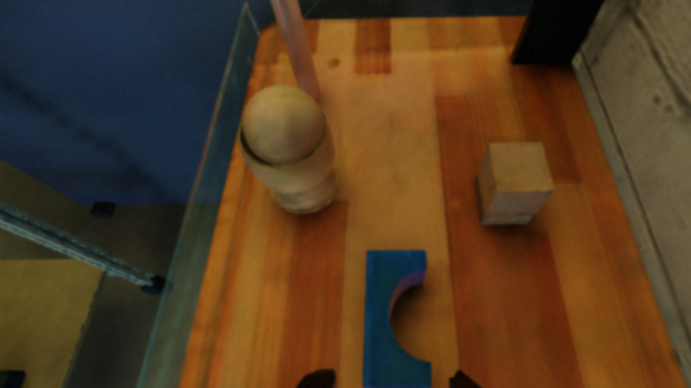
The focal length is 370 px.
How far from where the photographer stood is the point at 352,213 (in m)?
0.230

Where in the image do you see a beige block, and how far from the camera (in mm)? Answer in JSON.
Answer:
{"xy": [527, 180], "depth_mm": 177}

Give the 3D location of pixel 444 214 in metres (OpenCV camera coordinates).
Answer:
(0.061, 0.012, 0.221)

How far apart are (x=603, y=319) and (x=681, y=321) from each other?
34 millimetres

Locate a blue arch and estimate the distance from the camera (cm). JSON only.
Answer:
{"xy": [385, 372], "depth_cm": 16.1}

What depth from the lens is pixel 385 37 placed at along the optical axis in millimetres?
298

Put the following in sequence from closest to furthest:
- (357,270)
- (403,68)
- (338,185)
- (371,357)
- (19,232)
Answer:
(371,357) → (357,270) → (338,185) → (403,68) → (19,232)

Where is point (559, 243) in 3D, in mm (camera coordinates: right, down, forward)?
(125, 29, 203)

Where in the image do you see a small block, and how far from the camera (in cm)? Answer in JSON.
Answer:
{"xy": [501, 220], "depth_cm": 20.6}

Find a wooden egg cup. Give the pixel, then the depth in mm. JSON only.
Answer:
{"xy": [309, 173], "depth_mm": 192}

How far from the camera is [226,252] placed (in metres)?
0.228

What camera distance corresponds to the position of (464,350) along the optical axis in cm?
18.6

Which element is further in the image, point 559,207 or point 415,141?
point 415,141

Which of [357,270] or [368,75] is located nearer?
[357,270]

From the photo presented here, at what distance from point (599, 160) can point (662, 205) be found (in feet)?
0.184

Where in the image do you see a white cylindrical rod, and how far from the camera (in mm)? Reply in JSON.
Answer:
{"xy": [286, 19], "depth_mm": 216}

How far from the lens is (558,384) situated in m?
0.173

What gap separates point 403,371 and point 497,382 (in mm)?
55

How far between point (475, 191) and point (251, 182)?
0.466 ft

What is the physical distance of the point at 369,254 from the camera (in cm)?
18.5

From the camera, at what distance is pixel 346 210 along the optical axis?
23.1 cm

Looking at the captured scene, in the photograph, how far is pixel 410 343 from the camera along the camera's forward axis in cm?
19.1
